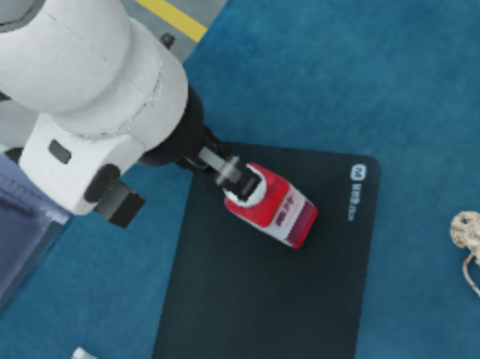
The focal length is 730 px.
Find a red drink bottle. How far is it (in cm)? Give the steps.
Position in the image: (269, 214)
Opposite edges: (259, 227), (288, 181)
Size in the image = √((288 - 259)² + (227 - 181)²) = 54 px
Real size ≈ 5.7 cm
Distance = focal length · real size / size in the image = 730 · 5.7 / 54 = 77.1 cm
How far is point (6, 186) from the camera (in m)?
1.141
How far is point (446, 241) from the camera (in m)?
0.839
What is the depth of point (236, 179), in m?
0.569
